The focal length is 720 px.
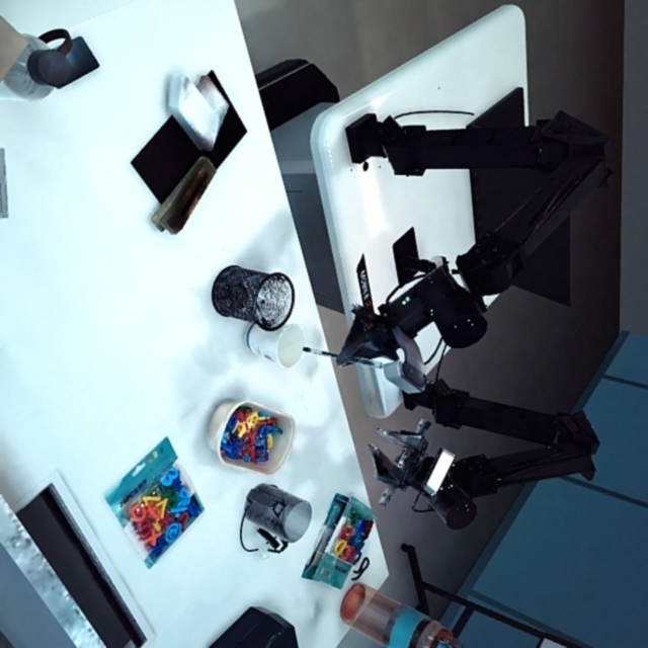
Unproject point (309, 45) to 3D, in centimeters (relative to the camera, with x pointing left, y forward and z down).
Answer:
(4.6, 224.3, -86.5)

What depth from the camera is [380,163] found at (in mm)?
1377

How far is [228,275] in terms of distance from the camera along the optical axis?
1.104 meters

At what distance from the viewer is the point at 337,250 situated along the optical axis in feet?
4.520

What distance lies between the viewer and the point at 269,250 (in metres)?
1.195

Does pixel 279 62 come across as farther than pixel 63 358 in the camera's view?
Yes

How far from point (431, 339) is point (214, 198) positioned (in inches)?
30.49

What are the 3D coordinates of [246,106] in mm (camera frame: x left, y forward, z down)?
(117, 1089, -327)

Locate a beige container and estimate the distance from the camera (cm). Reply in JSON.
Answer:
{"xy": [287, 442], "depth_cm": 127.1}

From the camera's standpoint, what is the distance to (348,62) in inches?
94.75

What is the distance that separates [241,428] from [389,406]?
0.507m

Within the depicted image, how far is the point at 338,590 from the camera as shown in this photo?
1.600 meters

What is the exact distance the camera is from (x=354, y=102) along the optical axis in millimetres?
1300

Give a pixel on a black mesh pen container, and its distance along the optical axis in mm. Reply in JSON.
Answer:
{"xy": [227, 298], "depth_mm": 1094}

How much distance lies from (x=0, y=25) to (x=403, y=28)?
7.627 ft

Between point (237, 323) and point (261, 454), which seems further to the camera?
point (261, 454)

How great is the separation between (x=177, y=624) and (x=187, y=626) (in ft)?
0.090

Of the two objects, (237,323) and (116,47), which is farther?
(237,323)

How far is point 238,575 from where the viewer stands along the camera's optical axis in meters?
1.310
